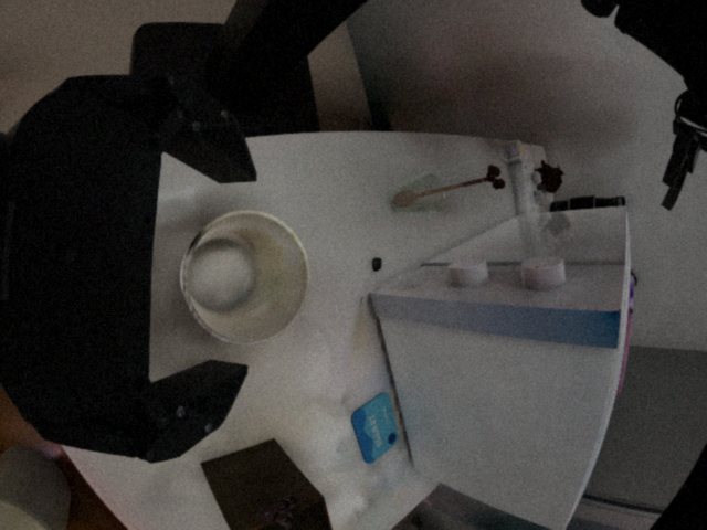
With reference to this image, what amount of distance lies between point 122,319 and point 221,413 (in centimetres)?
9.1

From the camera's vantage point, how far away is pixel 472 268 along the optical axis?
261 mm

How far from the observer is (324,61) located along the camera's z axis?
117.0 cm

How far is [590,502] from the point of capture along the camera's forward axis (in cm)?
34.3

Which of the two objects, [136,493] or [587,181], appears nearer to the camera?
[136,493]

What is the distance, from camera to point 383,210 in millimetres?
361

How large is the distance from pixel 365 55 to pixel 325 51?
20.0 cm

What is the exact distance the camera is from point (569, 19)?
0.56 metres

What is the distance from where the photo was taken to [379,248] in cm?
35.6

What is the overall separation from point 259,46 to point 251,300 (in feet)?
1.60

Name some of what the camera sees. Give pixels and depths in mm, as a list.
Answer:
- blue sachet (377, 432): 349 mm
- large white box (533, 285): 212 mm
- brown utensil (491, 172): 300 mm
- white power strip (527, 204): 587 mm
- small clear glass (401, 197): 333 mm
- white cup (238, 285): 249 mm

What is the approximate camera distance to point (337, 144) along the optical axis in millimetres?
320

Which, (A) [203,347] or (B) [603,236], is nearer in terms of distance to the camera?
(A) [203,347]

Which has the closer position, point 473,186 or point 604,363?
point 604,363

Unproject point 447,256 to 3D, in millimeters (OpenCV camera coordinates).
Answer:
(123, -11, 385)

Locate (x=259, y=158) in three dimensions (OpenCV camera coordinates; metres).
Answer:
(-0.089, -0.100, 0.265)

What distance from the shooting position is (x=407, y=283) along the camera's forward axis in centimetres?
32.9

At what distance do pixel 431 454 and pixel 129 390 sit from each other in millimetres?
390
